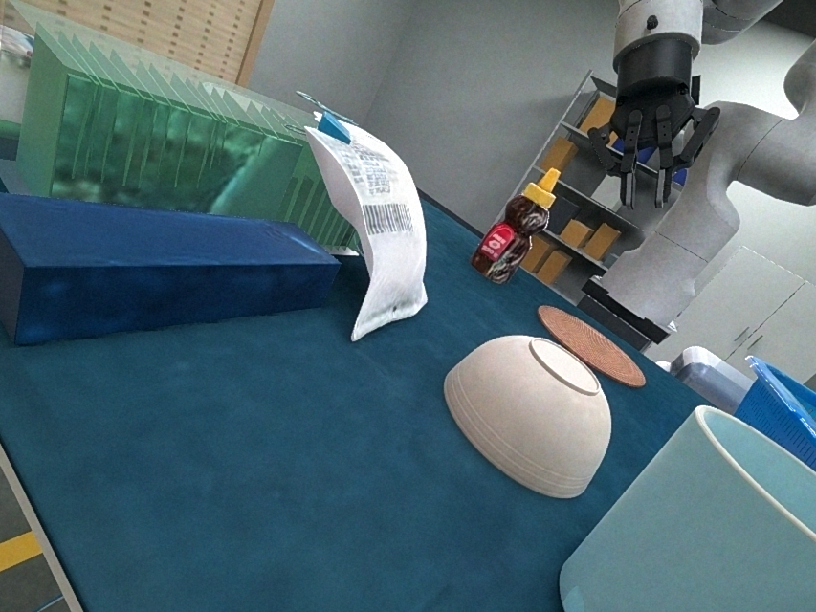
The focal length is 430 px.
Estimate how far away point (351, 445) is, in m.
0.210
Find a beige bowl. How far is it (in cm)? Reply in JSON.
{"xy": [556, 443], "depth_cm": 24.4}
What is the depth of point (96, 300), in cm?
17.9
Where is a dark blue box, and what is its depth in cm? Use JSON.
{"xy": [112, 315], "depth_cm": 18.8}
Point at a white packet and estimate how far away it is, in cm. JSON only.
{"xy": [393, 291], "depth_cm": 31.2}
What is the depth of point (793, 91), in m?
0.705
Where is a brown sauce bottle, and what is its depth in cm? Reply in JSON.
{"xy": [496, 259], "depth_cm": 57.3}
